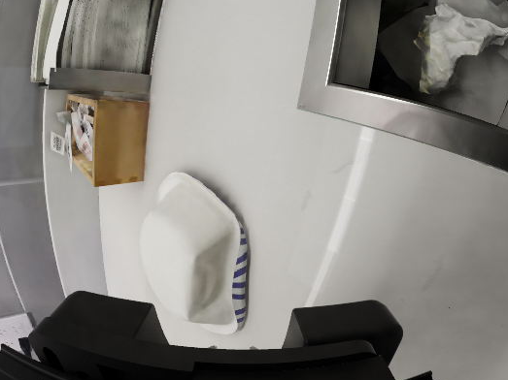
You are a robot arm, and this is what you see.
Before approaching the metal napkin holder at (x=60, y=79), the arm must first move 16.0 centimetres to the left and 17.3 centimetres up.
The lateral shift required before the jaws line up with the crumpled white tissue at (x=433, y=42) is 19.9 centimetres to the right.
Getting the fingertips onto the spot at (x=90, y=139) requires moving 15.3 centimetres to the left, 11.5 centimetres up and 13.8 centimetres forward.
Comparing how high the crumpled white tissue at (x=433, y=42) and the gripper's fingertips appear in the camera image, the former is higher.
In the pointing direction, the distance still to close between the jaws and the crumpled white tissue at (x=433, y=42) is 10.6 centimetres.
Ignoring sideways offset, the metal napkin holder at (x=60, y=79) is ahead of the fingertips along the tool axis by 9.5 centimetres.
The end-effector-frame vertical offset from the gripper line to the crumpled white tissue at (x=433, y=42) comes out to 21.8 centimetres up.
